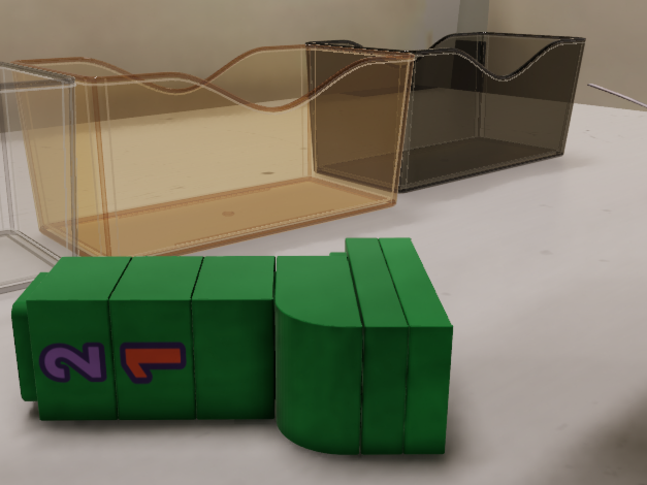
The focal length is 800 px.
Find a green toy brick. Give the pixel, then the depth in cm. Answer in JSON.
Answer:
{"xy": [158, 391], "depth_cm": 19.3}

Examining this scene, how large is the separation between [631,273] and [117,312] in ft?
0.655

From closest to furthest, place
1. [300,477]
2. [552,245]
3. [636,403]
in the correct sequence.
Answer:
1. [300,477]
2. [636,403]
3. [552,245]

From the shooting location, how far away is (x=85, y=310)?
18.5cm

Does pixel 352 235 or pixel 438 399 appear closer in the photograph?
pixel 438 399

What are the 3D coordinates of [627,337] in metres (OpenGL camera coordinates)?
(0.093, -0.029, -0.247)

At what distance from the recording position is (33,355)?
0.188m

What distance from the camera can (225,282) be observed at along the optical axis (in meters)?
0.197

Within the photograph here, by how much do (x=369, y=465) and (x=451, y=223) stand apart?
19.9 centimetres

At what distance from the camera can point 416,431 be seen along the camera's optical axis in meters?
0.181

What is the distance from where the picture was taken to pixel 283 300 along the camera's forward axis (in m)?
0.186

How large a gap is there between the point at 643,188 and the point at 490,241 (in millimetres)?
138

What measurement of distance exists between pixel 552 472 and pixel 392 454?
0.116 ft

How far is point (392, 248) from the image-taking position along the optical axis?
0.224m

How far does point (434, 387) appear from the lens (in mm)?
177

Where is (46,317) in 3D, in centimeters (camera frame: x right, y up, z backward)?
(-6.5, -1.7, -18.5)

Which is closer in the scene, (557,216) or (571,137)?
(557,216)

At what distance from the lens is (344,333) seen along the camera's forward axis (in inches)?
6.79
